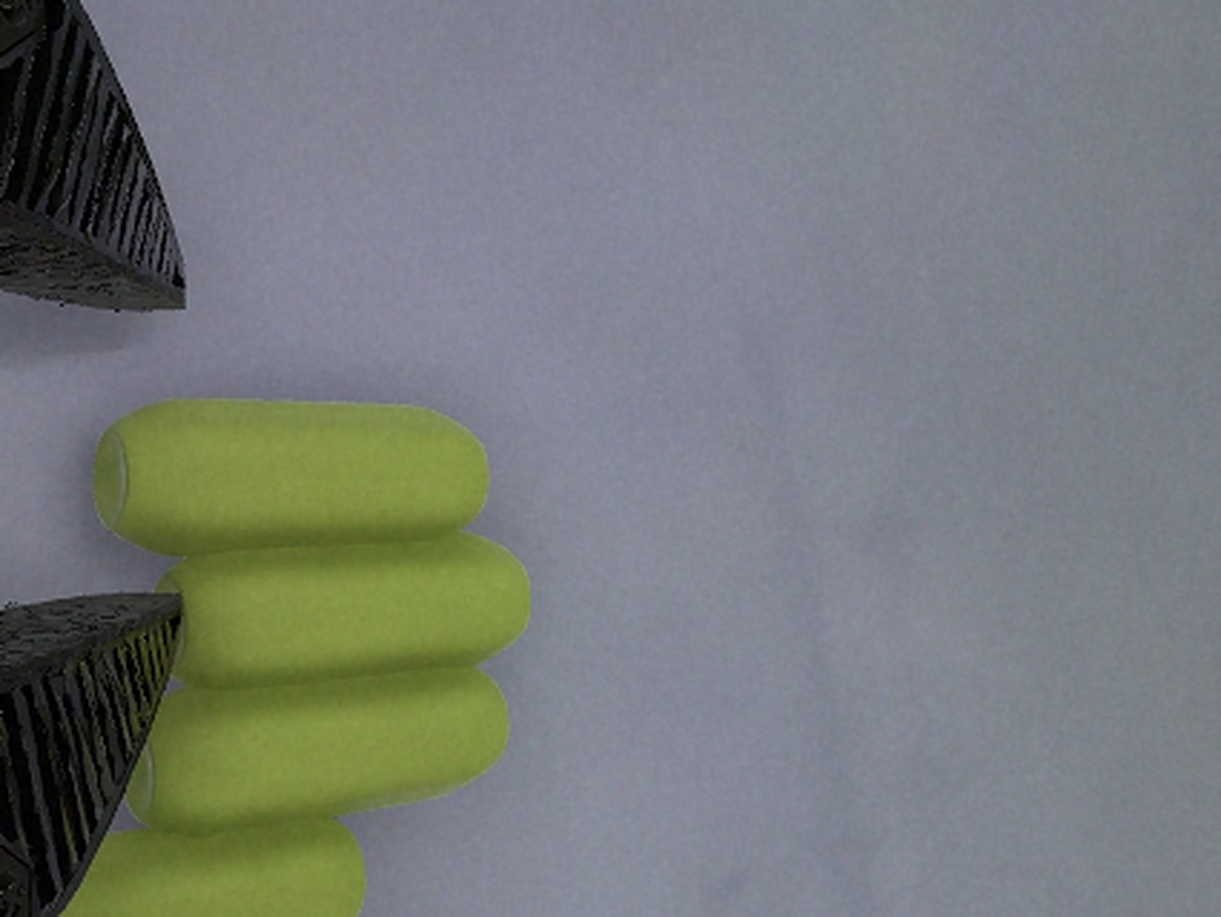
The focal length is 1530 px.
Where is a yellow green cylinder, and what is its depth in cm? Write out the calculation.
Location: (259, 477)
Edges: (91, 478), (490, 478)
Size in pixels = 490 − 91 = 399 px
Physical size ≈ 5.3 cm
Depth = focal length × physical size ÷ size in pixels = 1530 × 5.3 ÷ 399 = 20.3 cm
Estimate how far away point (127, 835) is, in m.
0.193
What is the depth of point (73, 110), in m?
0.155
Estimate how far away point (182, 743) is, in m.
0.191
